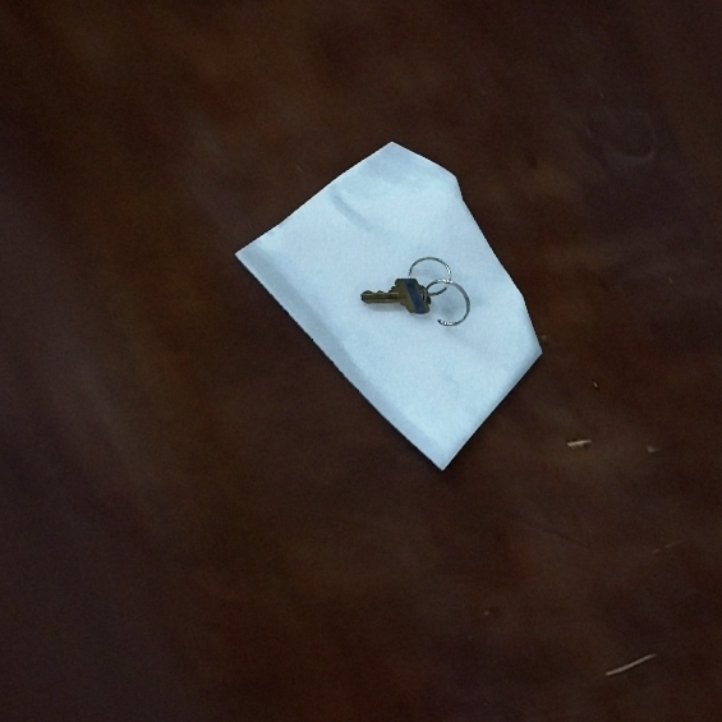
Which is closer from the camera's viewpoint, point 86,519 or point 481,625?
point 86,519

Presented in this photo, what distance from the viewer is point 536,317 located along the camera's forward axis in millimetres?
1918

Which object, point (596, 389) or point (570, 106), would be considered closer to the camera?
point (596, 389)

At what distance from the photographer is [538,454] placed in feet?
6.09

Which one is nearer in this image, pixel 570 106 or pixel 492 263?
pixel 492 263

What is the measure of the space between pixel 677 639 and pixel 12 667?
0.44 metres

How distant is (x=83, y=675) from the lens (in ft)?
5.12

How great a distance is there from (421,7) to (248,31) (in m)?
0.15

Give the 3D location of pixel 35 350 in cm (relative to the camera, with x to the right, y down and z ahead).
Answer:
(-14.9, -0.5, 164.9)

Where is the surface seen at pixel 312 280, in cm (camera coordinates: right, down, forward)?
(-2.4, -4.0, 180.6)

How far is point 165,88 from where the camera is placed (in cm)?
181.4

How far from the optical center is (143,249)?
5.697 feet

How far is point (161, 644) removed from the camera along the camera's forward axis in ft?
5.25

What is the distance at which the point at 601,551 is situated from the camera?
72.71 inches

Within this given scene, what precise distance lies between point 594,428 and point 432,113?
7.82 inches

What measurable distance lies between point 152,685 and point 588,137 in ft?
1.89

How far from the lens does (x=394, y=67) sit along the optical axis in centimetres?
195.4
